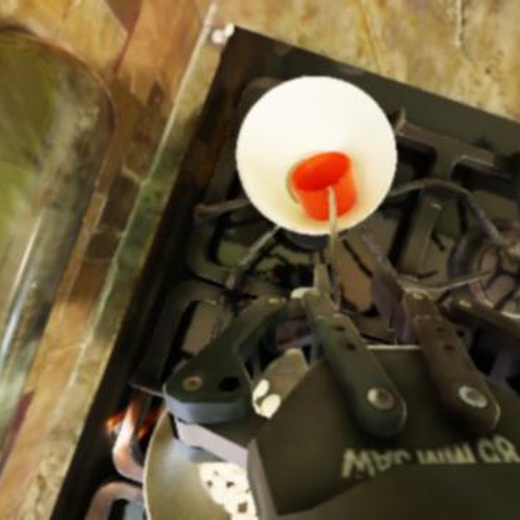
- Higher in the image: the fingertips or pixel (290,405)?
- the fingertips
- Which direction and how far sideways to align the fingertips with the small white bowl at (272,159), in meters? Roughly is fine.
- left 0.05m
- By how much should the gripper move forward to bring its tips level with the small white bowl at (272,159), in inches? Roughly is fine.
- 4in
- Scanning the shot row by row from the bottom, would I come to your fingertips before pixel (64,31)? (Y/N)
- Y
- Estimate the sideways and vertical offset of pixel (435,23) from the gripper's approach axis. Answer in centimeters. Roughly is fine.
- right 13cm, then up 21cm
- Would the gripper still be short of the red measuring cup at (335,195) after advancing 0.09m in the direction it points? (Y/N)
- N
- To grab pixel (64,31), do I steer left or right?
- left
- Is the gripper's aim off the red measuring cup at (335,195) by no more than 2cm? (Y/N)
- N
